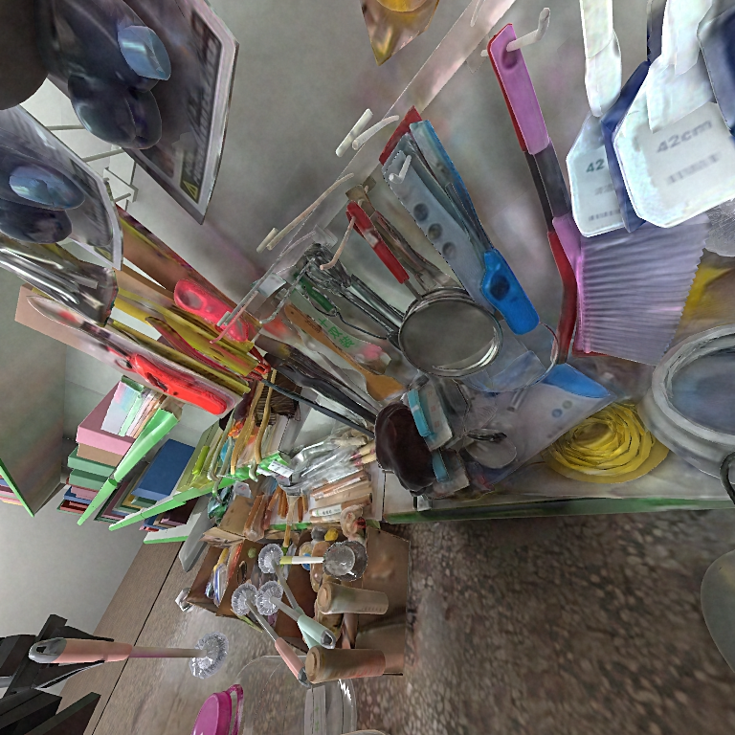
(1) Not the pixel distance, the real one: how far is the wooden spatula near [317, 340] from the pink hand broom near [649, 306]?
Solution: 52.6 cm
(2) Which is at a greater distance from the camera, the white handled brush near [684, 181] or the pink hand broom near [649, 306]?
Solution: the pink hand broom
(3) Between the spot at pixel [507, 527] and the spot at pixel [239, 305], what's the distance?
Solution: 78.2 cm
(4) Please give distance of the white handled brush near [684, 181] from the pink handled brush near [71, 651].
Solution: 92.3 cm
(5) Length of the straight line joining the spot at pixel [709, 176] and the spot at pixel [153, 717]?
Solution: 260.1 cm
(6) Pick the nearer of the pink handled brush near [71, 651] and the spot at pixel [679, 131].
Solution: the spot at pixel [679, 131]
(7) How far is the spot at pixel [624, 146] from the spot at pixel [679, 131]?
Solution: 2.7 cm
